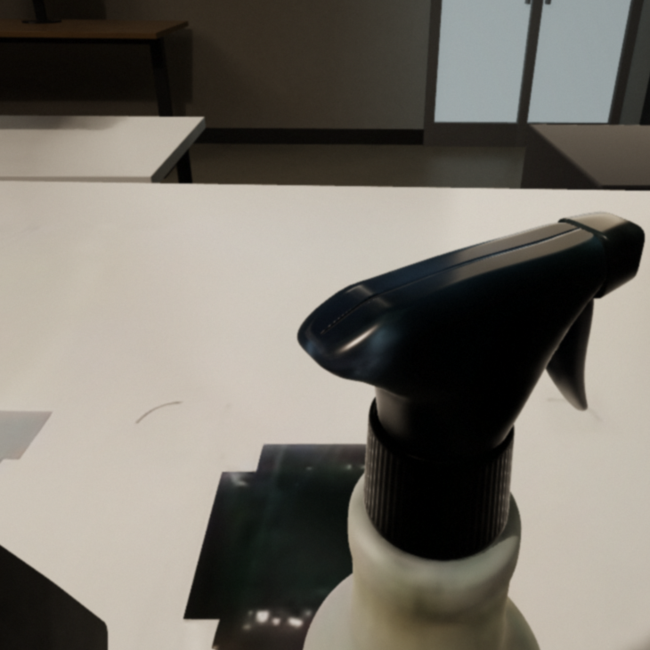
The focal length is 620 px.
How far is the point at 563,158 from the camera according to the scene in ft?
4.21

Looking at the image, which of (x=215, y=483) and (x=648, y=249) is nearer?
(x=215, y=483)

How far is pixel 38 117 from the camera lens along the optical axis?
51.90 inches

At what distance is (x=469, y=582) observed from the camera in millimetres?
133

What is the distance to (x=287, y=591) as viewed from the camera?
1.126 ft

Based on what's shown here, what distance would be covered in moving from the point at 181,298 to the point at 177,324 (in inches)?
1.98

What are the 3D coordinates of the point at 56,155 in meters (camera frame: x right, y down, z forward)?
(-0.456, -0.291, 1.072)

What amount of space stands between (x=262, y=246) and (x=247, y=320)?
0.565 ft

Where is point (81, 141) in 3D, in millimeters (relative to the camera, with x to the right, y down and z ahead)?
(-447, -340, 1153)

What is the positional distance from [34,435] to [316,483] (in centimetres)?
20.5

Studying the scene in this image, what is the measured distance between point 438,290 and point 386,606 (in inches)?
3.09

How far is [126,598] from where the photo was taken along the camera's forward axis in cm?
34.4

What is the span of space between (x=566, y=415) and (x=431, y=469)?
376 mm

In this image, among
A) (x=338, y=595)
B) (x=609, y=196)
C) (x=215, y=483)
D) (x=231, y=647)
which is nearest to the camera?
(x=338, y=595)

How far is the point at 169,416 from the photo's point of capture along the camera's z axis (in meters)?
0.47

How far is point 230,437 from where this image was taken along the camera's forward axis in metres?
0.45

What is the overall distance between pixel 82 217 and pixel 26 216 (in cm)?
7.3

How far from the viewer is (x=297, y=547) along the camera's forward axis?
36.7 cm

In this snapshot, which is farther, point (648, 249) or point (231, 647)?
point (648, 249)

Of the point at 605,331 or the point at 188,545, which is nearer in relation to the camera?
the point at 188,545

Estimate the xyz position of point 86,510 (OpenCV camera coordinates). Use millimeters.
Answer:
(-144, 111, 396)

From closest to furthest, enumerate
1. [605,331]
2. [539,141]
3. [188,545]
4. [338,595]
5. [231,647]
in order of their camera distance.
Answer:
1. [338,595]
2. [231,647]
3. [188,545]
4. [605,331]
5. [539,141]

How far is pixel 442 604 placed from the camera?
135mm
